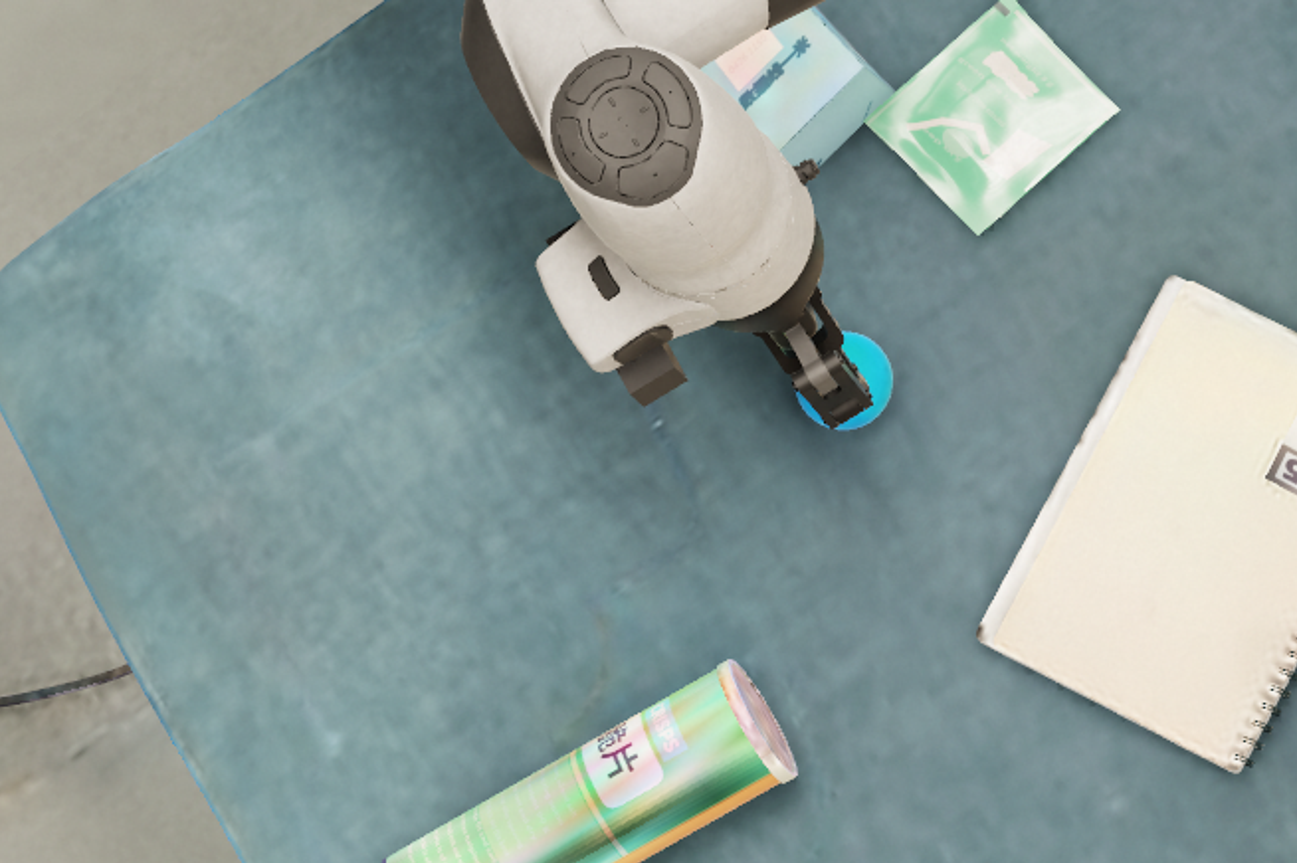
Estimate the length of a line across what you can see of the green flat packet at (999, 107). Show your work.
Actual size ≈ 9.8 cm
Edge pixels: (921, 178), (1063, 51)
Size in the image = sqrt((1063 - 921)^2 + (178 - 51)^2) = 191 px
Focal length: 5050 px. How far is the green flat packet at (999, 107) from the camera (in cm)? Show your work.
Depth = focal length * actual size / size in the image = 5050 * 9.8 / 191 = 259.1 cm
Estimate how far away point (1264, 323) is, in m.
2.560
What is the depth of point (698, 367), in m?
2.661
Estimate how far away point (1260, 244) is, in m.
2.580
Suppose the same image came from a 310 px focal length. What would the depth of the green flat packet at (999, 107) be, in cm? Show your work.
Depth = focal length * actual size / size in the image = 310 * 9.8 / 191 = 15.9 cm
